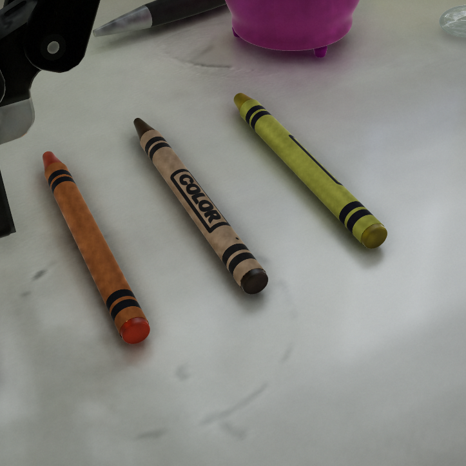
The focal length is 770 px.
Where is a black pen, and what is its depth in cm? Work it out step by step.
Location: (178, 6)
Opposite edges: (155, 0), (163, 24)
Apparent size = sqrt((163 - 155)^2 + (24 - 0)^2) = 25 px
Physical size ≈ 1.0 cm
Depth = focal length * physical size / apparent size = 770 * 1.0 / 25 = 30.8 cm
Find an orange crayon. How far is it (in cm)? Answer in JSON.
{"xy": [118, 302], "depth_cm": 19.5}
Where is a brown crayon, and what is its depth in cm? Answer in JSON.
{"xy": [166, 161], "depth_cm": 24.2}
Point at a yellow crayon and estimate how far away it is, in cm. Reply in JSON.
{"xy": [355, 218], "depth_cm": 21.4}
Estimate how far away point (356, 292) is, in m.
0.20
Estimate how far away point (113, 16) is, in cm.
34.9
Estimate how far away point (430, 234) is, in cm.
21.8
